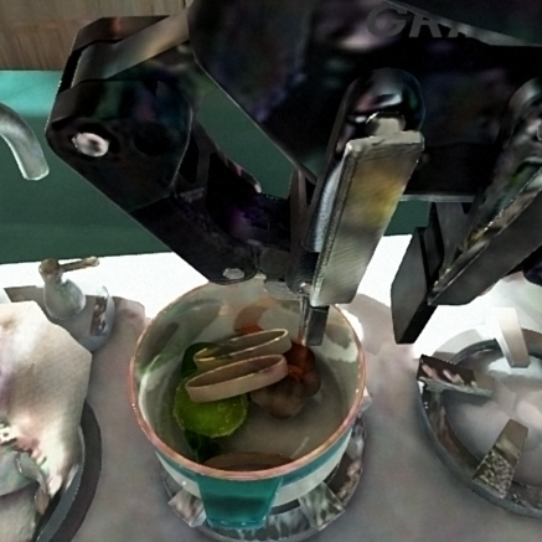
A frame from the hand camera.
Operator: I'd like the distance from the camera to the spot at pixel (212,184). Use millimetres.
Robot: around 129 mm
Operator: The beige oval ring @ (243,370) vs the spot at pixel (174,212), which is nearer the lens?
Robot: the spot at pixel (174,212)
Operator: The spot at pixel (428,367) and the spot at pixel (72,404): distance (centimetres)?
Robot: around 23.2 cm
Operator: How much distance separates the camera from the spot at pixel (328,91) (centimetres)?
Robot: around 8.0 cm
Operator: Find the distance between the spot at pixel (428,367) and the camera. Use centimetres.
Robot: around 33.9 cm
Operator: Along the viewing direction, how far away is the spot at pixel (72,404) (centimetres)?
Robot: around 33.6 cm
